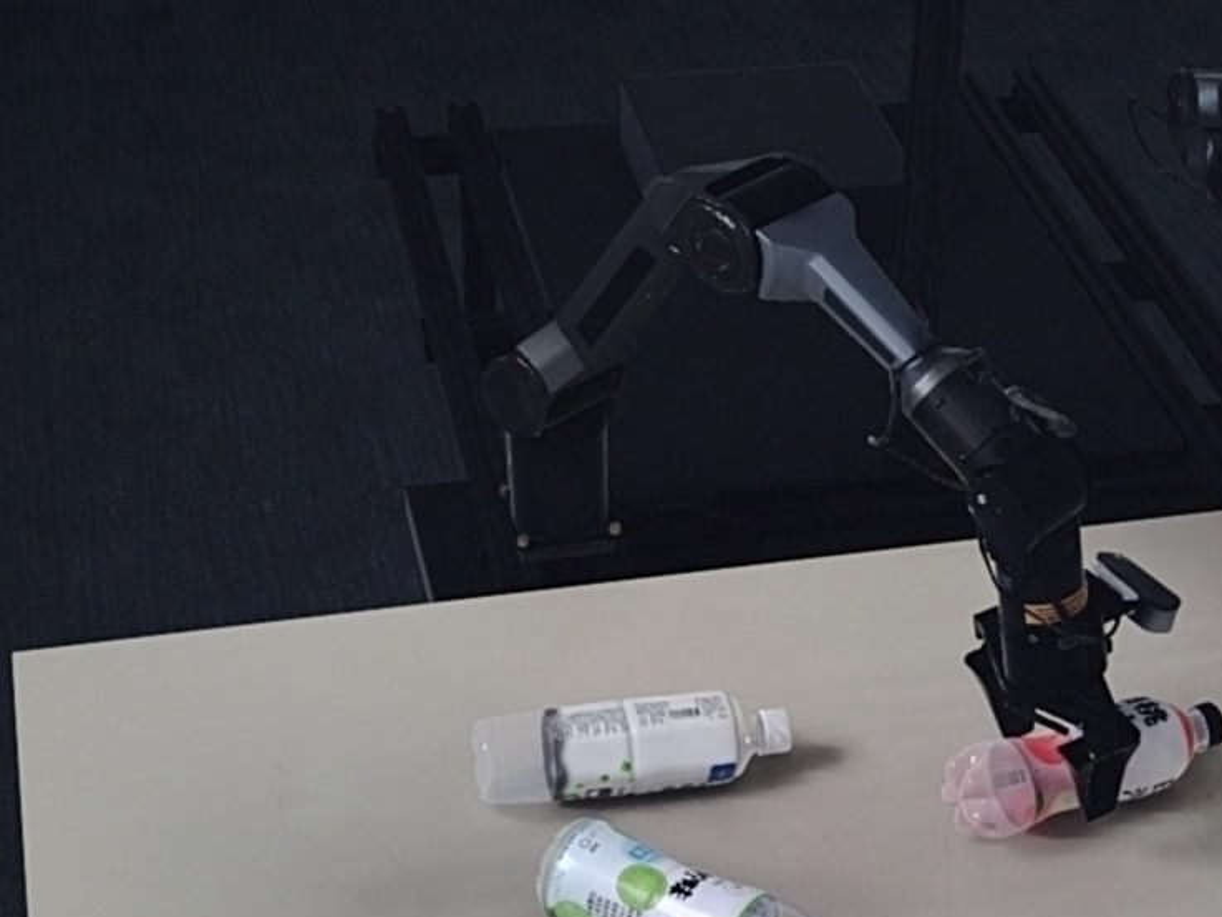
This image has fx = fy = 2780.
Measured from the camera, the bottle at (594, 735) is 185 centimetres away.
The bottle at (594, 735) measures 6 centimetres across.
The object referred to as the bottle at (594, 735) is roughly 20 centimetres long.
